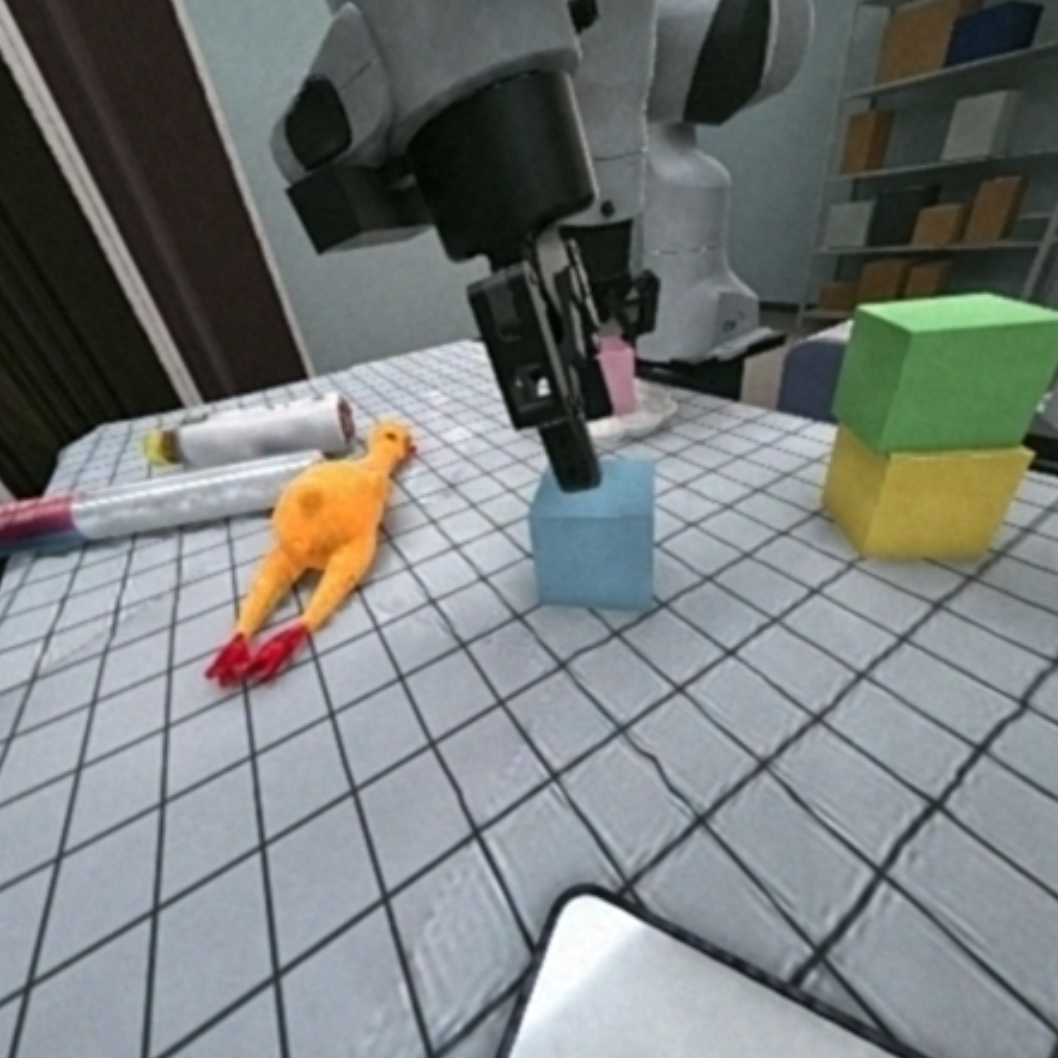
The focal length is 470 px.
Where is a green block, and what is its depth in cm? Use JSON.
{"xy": [980, 386], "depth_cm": 24.6}
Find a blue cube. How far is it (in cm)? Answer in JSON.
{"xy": [611, 563], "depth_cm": 27.1}
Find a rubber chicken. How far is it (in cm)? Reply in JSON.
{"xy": [329, 527], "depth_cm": 32.6}
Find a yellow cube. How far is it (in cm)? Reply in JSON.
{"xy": [944, 525], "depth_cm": 28.3}
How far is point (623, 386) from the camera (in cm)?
50.5
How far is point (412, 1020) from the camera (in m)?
0.148
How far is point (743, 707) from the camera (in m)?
0.225
